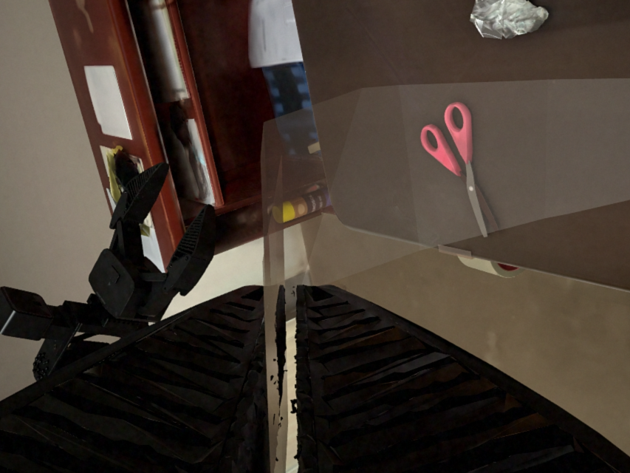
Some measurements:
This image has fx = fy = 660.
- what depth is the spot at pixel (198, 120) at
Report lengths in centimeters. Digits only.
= 165.8
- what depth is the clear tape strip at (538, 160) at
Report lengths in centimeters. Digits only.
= 21.3
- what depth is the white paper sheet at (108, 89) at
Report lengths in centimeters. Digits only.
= 160.0
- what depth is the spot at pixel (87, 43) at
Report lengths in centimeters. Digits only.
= 162.5
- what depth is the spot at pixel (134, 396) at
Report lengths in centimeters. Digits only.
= 6.0
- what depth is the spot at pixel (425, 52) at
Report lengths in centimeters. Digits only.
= 65.5
